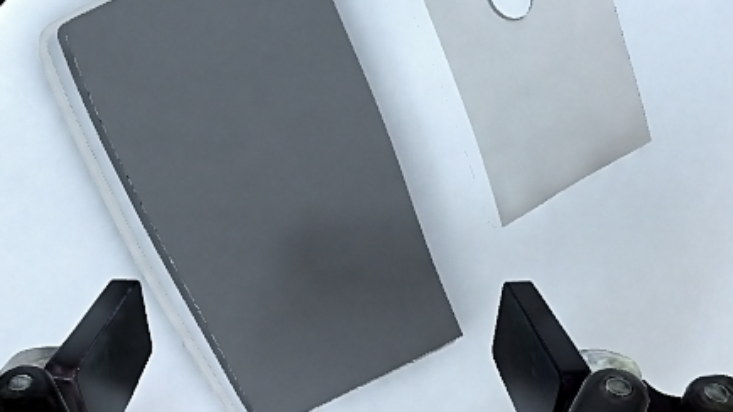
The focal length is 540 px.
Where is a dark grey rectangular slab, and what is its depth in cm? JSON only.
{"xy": [287, 269], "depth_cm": 17.7}
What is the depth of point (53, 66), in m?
0.164
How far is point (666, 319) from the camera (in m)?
0.241
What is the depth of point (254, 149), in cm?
16.8
